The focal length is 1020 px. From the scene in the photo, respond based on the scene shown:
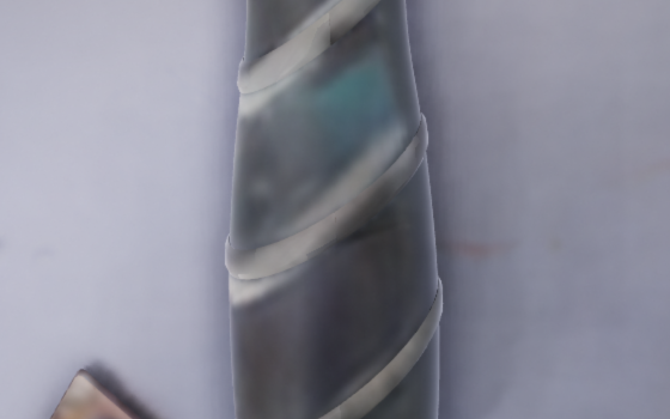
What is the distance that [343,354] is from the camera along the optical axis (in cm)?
11.4

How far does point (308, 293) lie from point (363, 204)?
12 millimetres

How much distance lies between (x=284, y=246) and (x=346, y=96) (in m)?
0.018

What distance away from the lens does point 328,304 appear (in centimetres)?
11.3

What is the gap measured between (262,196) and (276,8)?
0.068 ft

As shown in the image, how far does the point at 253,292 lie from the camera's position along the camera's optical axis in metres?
0.117

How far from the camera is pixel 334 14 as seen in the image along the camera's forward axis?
0.355 ft

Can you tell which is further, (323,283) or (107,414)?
(107,414)

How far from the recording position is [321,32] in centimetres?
10.9

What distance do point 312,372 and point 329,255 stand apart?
0.045 ft

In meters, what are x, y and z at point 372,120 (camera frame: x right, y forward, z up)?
(0.004, 0.111, 0.010)

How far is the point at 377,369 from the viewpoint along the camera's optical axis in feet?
0.380

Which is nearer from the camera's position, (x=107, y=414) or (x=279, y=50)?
(x=279, y=50)

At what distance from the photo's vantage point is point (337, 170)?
0.363ft

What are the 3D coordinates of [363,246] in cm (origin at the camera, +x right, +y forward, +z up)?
(0.3, 11.2, -0.4)

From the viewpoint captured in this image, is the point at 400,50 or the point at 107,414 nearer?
the point at 400,50

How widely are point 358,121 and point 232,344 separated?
0.032 metres

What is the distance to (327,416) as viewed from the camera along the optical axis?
116 millimetres

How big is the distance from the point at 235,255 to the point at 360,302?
0.016 m

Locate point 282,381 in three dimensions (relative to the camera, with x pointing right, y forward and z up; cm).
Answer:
(-0.6, 11.7, -2.0)

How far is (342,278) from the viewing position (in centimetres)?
11.3
